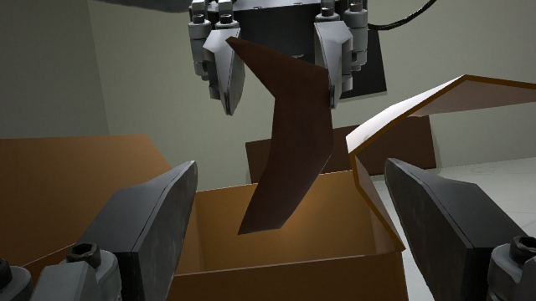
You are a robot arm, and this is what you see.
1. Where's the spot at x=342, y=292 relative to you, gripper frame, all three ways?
50 millimetres right, 174 millimetres down and 158 millimetres forward
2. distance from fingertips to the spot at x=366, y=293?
242 millimetres
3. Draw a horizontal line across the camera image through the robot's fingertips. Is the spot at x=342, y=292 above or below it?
below
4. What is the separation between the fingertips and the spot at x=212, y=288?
258 millimetres
